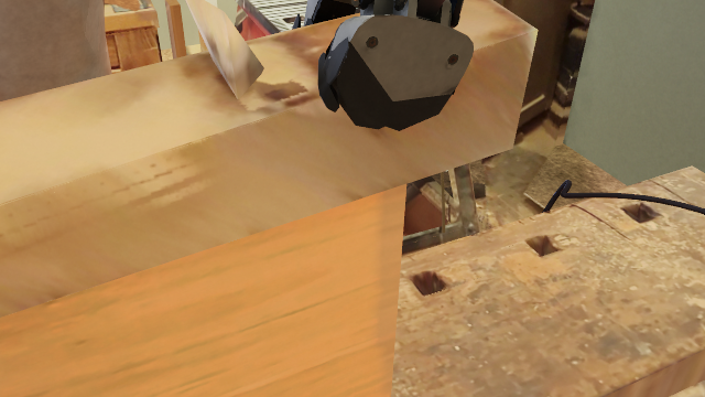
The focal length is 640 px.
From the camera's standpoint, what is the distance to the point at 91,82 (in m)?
0.274

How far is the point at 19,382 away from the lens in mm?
306

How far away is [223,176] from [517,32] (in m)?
0.157

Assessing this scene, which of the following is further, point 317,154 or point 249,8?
point 249,8

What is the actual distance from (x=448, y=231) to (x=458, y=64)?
4.372 feet

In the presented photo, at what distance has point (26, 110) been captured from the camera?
0.260m

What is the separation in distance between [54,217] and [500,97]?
0.211 meters

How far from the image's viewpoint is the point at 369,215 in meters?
0.351

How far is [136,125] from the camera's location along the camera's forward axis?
10.09 inches

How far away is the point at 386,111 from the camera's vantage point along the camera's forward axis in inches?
10.75

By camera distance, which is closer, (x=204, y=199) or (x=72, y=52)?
(x=204, y=199)

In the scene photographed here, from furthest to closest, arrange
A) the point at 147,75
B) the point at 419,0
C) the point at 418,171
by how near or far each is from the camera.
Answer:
1. the point at 418,171
2. the point at 147,75
3. the point at 419,0

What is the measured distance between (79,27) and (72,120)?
1.227 ft

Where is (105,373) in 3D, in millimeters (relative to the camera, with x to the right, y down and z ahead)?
(-125, 89, 327)

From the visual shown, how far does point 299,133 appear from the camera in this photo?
0.271 metres

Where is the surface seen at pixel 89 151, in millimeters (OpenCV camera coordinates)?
(-100, -18, 245)

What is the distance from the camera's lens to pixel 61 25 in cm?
56.9

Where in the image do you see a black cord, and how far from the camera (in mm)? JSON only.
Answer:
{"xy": [664, 201], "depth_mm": 720}
